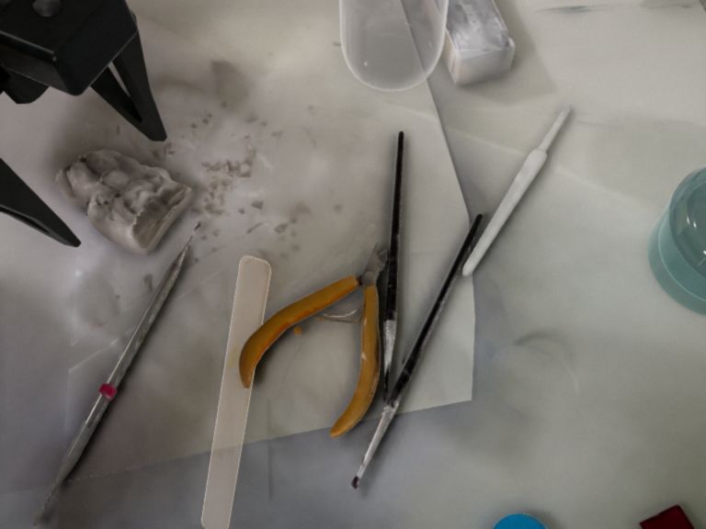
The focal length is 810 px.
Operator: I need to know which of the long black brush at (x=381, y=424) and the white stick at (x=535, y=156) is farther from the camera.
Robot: The white stick.
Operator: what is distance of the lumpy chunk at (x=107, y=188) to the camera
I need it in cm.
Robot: 44.6 centimeters.
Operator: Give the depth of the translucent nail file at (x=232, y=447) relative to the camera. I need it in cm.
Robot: 40.1 centimeters.
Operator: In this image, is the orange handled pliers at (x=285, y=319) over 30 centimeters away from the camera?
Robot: Yes.
